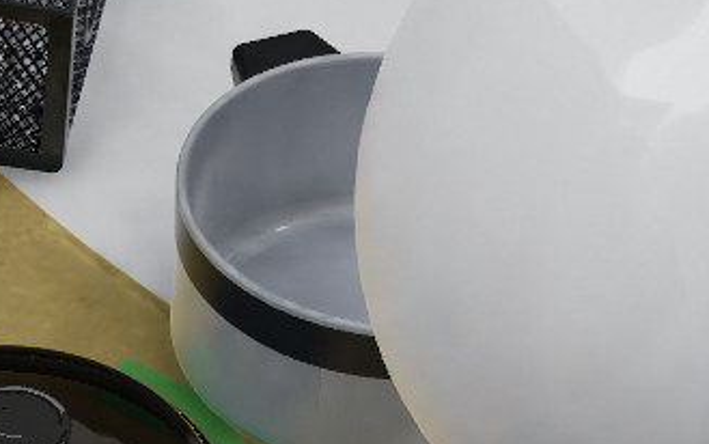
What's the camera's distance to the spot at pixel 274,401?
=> ~59.4 inches
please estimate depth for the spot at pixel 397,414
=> ~59.1 inches
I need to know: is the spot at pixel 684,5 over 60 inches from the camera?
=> no
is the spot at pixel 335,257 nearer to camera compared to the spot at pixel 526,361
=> no
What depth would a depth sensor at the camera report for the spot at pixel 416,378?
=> ~30.7 inches
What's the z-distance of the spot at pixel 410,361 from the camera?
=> ~30.6 inches
